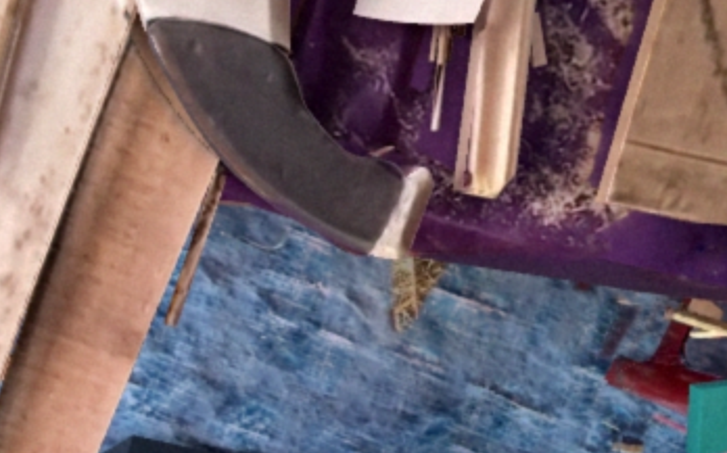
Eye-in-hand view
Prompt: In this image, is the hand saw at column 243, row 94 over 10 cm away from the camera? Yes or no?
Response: yes

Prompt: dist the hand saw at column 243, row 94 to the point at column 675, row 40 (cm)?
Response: About 16.7 cm apart.

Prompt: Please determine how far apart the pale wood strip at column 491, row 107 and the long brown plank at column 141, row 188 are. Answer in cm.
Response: ~16.0 cm

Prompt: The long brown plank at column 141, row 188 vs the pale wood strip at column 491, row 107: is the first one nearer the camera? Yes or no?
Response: yes

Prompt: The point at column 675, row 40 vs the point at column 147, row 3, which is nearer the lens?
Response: The point at column 147, row 3.

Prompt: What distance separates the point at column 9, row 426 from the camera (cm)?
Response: The camera is 21.1 cm from the point at column 9, row 426.

